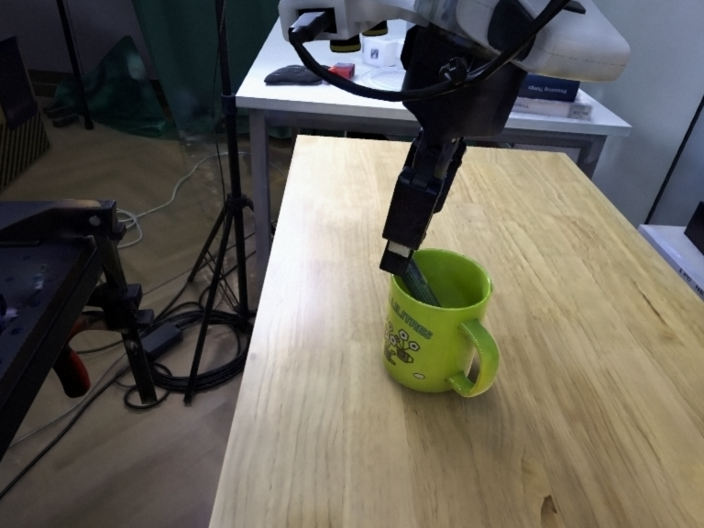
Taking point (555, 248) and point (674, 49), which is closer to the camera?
point (555, 248)

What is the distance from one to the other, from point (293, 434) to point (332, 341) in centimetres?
10.8

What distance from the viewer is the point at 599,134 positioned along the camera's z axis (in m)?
0.99

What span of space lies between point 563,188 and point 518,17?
624 millimetres

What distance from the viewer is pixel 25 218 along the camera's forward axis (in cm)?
43.2

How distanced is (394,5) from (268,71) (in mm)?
878

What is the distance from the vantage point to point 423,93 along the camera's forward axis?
0.22 m

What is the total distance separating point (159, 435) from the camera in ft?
3.81

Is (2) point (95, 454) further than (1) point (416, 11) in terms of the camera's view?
Yes

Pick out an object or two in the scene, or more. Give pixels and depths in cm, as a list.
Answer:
- lime green mug (423,353): 40.3 cm
- power brick (170,339): 136.3 cm
- black stand (244,314): 142.3 cm
- white book (555,108): 98.3 cm

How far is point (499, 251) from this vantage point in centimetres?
62.5

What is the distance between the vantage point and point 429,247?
2.049 feet

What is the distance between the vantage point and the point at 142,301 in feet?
5.04

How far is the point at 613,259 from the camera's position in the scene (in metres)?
0.62

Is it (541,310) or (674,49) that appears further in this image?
(674,49)

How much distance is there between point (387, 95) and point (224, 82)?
3.050ft

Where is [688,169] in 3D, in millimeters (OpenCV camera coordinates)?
(928, -261, 1300)

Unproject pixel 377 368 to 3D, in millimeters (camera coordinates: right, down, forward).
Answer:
(24, 95, 451)
